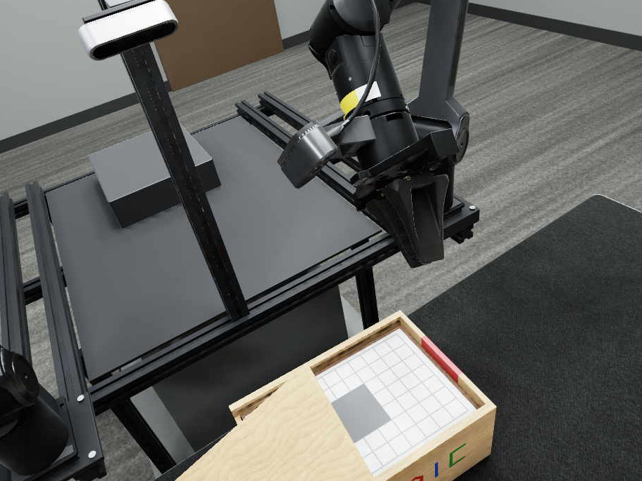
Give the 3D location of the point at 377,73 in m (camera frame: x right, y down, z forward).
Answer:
(0.049, -0.145, 0.427)

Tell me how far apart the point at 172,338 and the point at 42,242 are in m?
0.43

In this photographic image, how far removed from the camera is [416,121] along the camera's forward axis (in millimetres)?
722

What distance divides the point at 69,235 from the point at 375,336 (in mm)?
763

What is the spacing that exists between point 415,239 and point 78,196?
0.99m

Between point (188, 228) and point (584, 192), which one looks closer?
point (188, 228)

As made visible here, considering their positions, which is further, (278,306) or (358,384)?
(278,306)

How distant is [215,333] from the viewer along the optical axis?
0.76 meters

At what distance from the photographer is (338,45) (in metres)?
0.44

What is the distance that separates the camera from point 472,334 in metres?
0.66

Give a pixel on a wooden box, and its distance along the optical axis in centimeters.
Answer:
(416,467), 45.7 centimeters

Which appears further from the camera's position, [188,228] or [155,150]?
[155,150]

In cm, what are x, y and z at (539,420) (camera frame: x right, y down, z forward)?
(24.5, 20.2, 55.8)

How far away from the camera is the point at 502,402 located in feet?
1.91

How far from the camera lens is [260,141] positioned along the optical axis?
121.7cm

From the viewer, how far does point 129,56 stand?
50.7cm

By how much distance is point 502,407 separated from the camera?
57.7 cm

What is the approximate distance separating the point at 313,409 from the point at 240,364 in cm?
71.3
